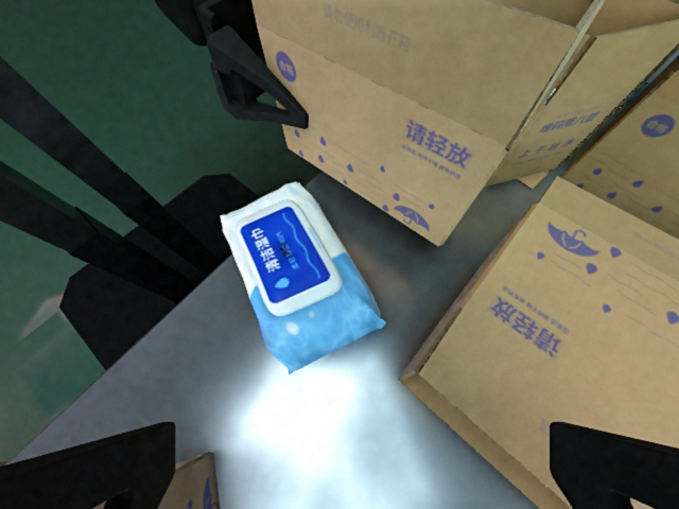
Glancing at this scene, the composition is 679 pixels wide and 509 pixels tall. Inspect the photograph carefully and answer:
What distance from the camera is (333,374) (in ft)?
0.740

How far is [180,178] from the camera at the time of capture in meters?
1.239

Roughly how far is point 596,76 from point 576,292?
16.6 cm

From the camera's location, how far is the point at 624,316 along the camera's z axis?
155 millimetres

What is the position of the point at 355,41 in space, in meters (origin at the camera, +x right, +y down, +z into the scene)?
(0.008, -0.108, 0.137)

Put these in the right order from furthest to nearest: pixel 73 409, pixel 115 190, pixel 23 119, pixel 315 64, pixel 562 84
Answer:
pixel 115 190
pixel 23 119
pixel 73 409
pixel 562 84
pixel 315 64

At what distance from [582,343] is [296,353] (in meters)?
0.172

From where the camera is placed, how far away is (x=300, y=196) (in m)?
0.256

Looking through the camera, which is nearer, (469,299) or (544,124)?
(469,299)

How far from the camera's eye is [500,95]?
0.367 ft

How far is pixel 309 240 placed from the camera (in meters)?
0.231

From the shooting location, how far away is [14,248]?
1.101 metres

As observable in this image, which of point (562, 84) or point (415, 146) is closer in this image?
point (415, 146)

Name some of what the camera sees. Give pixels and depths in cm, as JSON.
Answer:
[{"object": "blue white wipe pack", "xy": [306, 286], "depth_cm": 20.8}]

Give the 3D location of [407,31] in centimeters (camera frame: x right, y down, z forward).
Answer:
(3.0, -9.7, 11.8)

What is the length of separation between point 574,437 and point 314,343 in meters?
0.153

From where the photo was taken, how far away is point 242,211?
0.251 meters

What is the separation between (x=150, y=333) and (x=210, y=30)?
0.251 m
